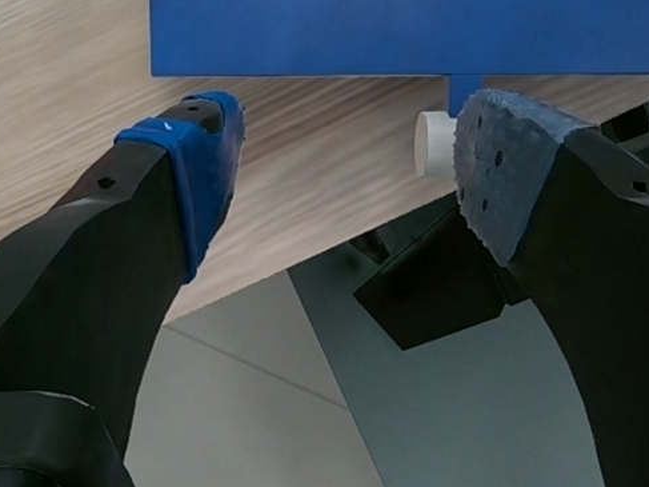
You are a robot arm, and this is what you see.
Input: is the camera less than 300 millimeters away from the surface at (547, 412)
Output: no
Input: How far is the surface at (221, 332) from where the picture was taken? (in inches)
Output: Close to 36 inches.
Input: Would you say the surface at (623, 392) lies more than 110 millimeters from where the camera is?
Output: no
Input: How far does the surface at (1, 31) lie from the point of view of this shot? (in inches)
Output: Approximately 7 inches.
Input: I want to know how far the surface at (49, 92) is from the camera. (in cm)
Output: The surface at (49, 92) sits about 18 centimeters away.
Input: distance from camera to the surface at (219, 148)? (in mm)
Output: The camera is 95 millimeters from the surface at (219, 148).
